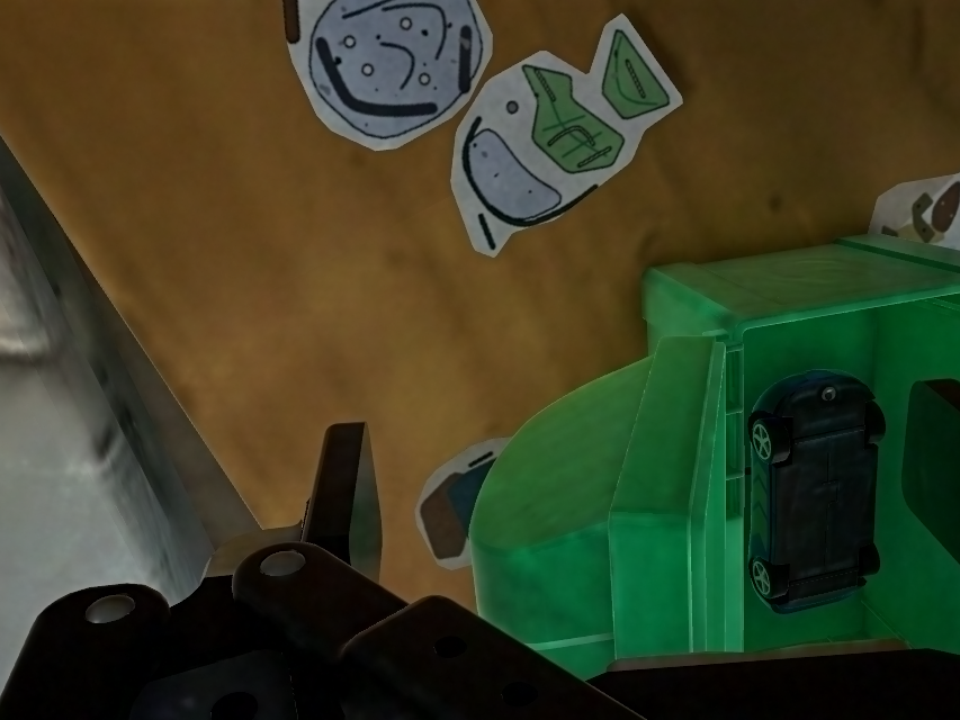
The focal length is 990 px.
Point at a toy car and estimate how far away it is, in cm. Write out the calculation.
Position in the image: (807, 440)
Edges: (752, 489), (875, 494)
Apparent span = √((875 − 752)² + (494 − 489)²) = 123 px
Real span ≈ 3.3 cm
Distance = focal length × real span ÷ apparent span = 990 × 3.3 ÷ 123 = 26.6 cm
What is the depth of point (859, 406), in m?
0.258
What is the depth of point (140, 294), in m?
0.239
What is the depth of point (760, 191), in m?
0.262
